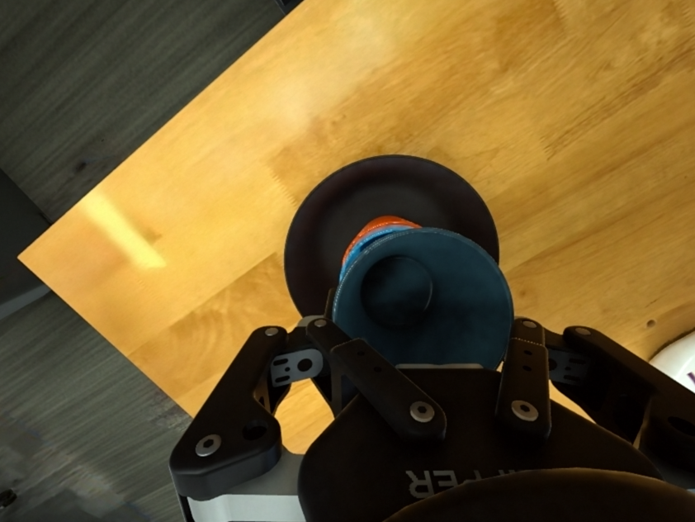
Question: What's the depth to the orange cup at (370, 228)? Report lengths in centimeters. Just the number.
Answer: 19

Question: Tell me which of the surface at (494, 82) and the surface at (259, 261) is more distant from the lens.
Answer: surface at (259, 261)

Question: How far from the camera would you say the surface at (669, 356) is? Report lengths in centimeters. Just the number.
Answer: 29

